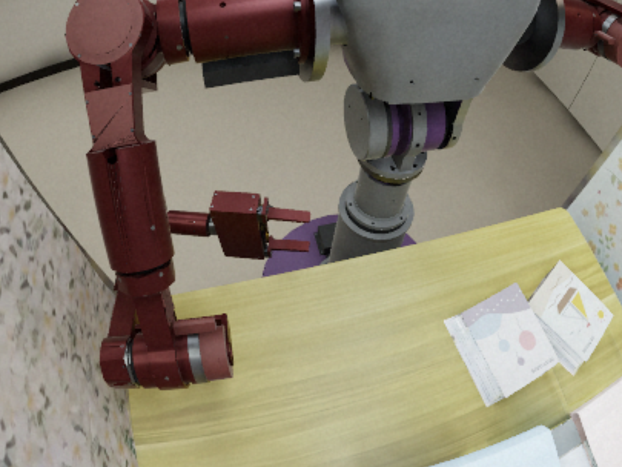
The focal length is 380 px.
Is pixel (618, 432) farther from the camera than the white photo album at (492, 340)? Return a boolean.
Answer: false
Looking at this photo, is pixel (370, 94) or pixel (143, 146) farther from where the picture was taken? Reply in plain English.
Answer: That would be pixel (370, 94).
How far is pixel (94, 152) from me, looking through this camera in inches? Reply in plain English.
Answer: Looks like 12.3 in.
